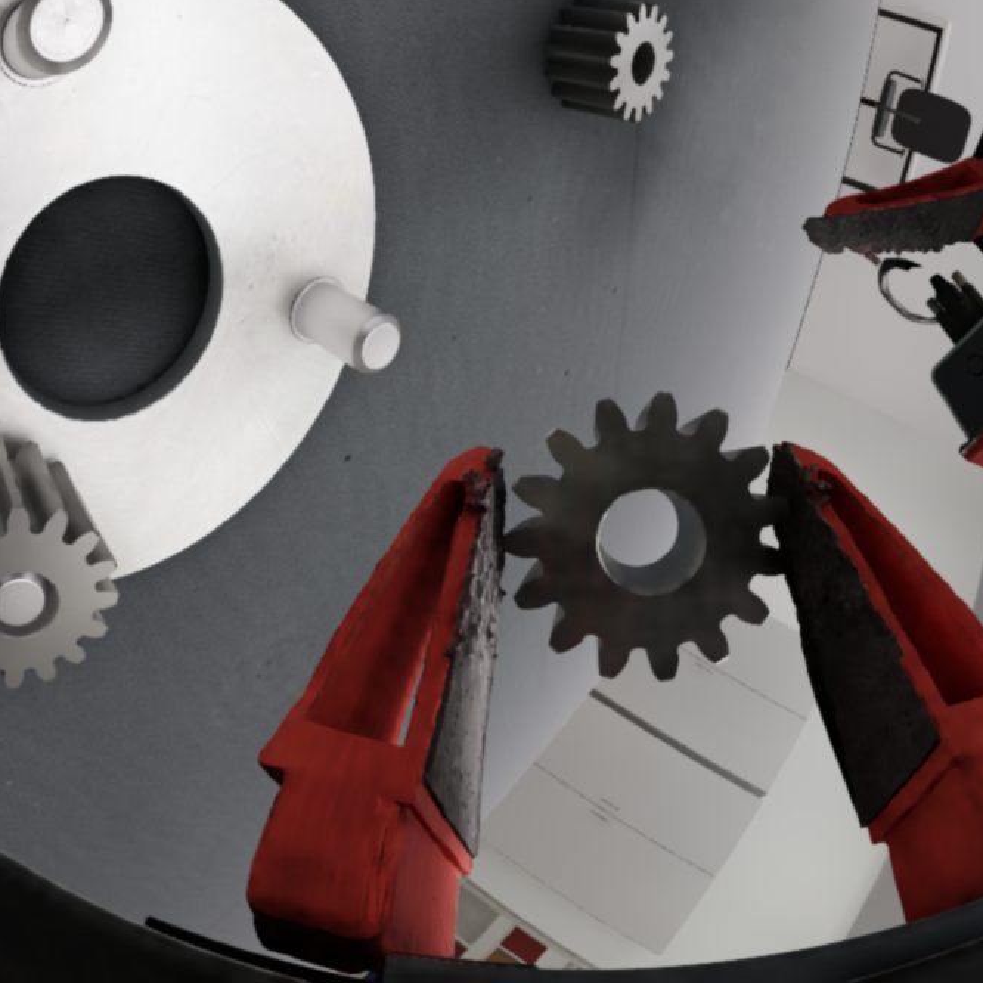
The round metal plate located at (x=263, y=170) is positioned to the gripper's left.
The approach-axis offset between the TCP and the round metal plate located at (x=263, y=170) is 4 cm.
